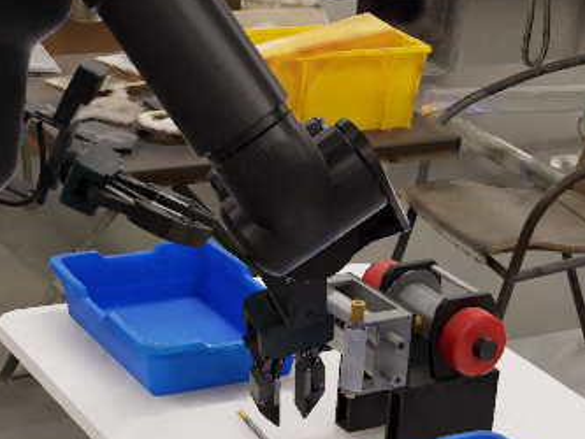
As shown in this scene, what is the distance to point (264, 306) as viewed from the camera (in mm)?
1823

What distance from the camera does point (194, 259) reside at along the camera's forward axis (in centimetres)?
244.2

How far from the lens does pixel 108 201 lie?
2.012 metres

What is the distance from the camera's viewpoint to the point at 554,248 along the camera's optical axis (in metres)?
3.718

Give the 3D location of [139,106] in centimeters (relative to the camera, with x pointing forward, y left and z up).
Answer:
(335.9, 28.3, 21.0)

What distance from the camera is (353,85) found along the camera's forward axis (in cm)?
325.5

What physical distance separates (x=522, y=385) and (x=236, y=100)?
1015 mm

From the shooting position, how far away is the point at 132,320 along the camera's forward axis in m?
2.361

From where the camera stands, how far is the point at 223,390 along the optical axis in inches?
85.98

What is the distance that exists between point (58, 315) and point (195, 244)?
399 mm

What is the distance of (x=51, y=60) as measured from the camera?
3.566m

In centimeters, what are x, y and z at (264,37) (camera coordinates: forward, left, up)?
(333.2, 5.2, 33.3)

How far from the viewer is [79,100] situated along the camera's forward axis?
6.580 feet

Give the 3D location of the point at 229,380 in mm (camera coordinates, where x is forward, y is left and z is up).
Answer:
(2188, 77, -195)

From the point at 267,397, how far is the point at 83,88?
0.403 m

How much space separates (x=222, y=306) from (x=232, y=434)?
346mm
